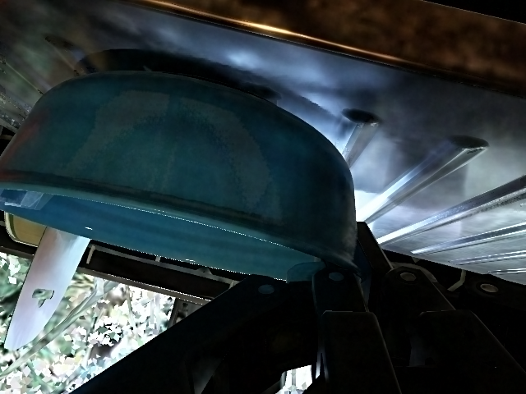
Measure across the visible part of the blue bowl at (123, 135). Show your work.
Real size ≈ 8.6 cm
Edges: (17, 131), (354, 204)
Size in the image = √((354 - 17)² + (204 - 131)²) = 345 px
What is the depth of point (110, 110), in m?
0.109
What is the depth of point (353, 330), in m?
0.096
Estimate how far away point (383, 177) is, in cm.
18.6
